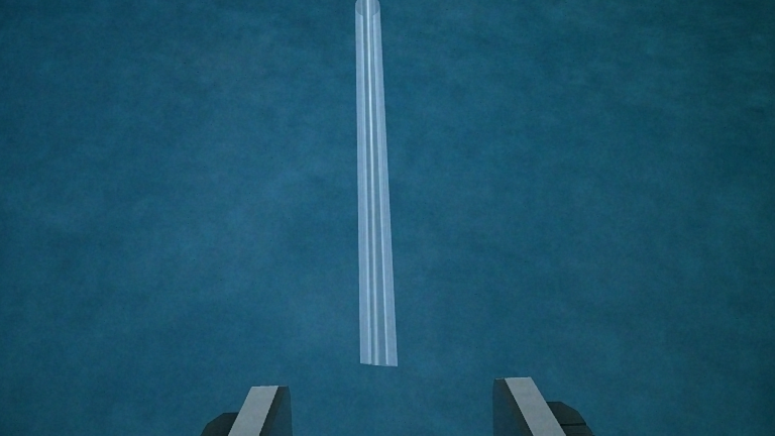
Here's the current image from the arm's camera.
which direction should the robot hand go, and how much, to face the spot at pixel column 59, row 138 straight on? 12.5 cm to the left and 4.9 cm up
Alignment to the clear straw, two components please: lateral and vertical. 0.6 cm to the left and 3.1 cm up
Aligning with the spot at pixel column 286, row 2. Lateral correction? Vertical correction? 4.4 cm to the left and 10.8 cm up
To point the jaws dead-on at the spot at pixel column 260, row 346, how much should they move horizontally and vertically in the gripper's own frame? 3.9 cm to the left and 1.1 cm down
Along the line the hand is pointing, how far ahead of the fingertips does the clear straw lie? 12.5 cm
